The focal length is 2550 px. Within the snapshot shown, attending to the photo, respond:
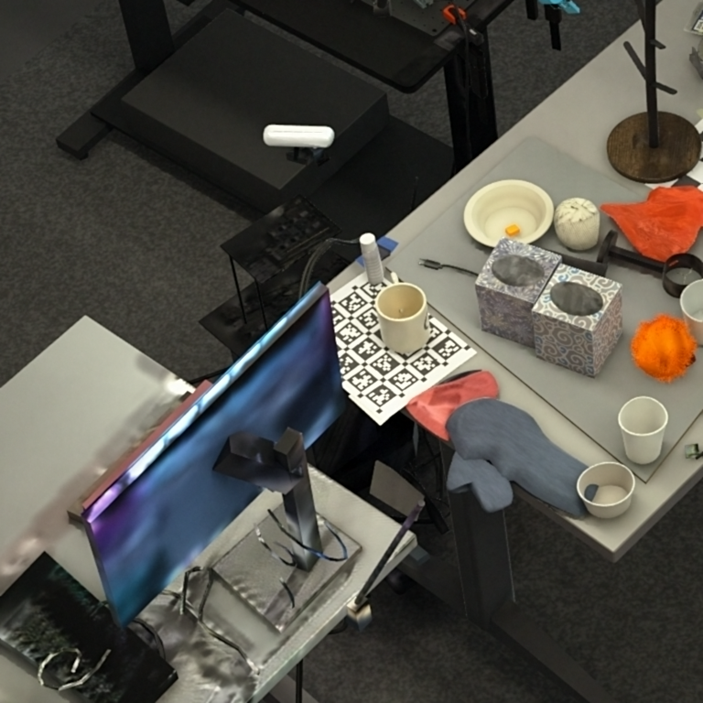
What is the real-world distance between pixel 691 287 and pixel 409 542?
0.653m

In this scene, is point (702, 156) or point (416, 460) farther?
point (416, 460)

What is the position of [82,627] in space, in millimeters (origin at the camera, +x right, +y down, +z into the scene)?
(-426, 438, 4047)

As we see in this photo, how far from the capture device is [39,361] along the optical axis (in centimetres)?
444.4

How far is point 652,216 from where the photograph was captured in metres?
4.454

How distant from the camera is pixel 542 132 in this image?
4.654 meters

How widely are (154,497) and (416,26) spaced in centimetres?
139.9

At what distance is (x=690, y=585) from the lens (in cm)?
487.7

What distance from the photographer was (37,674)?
3981 millimetres

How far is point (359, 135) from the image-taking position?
5.557 meters

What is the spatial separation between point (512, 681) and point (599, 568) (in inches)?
11.82

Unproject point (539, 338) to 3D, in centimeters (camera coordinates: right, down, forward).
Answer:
(31.4, -2.2, 426.0)

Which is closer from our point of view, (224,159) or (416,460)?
(416,460)

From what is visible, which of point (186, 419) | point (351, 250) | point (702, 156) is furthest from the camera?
point (351, 250)

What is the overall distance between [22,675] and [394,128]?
1978mm

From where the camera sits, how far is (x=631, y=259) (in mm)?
4379

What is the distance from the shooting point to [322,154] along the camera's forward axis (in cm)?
462.2
